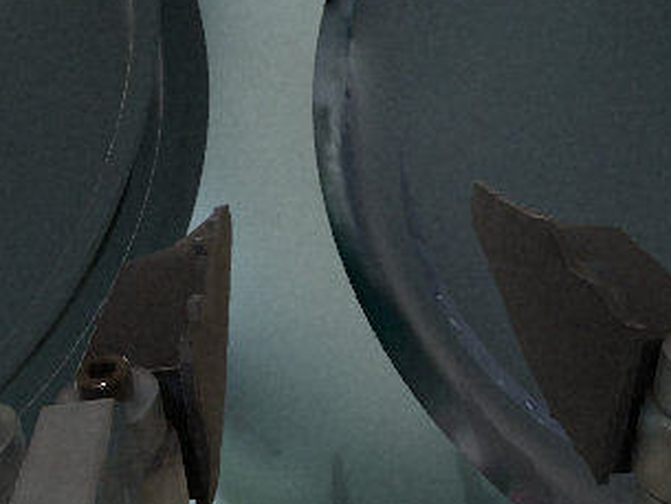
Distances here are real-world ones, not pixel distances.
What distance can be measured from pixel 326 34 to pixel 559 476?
159 millimetres

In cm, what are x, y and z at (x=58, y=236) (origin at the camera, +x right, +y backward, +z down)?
(-10.9, -26.3, -0.6)

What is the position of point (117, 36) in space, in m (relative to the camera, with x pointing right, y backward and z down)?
(-0.088, -0.269, -0.087)

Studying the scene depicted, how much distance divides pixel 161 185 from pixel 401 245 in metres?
0.093

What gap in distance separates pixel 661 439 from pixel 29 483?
59mm

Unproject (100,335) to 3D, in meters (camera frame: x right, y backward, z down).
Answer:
(-0.027, -0.078, 0.010)

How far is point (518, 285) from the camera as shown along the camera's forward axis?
4.16 inches

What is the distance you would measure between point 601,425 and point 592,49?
0.883ft

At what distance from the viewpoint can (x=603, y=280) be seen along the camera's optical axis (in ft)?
0.272

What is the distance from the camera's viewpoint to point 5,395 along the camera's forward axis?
0.272 metres

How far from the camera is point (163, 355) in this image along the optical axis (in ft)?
0.242

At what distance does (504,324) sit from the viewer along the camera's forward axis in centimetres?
27.3

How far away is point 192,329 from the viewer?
77mm

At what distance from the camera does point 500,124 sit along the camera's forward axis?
11.80 inches

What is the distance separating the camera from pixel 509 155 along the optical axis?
0.978 feet

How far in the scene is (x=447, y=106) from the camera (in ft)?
0.963
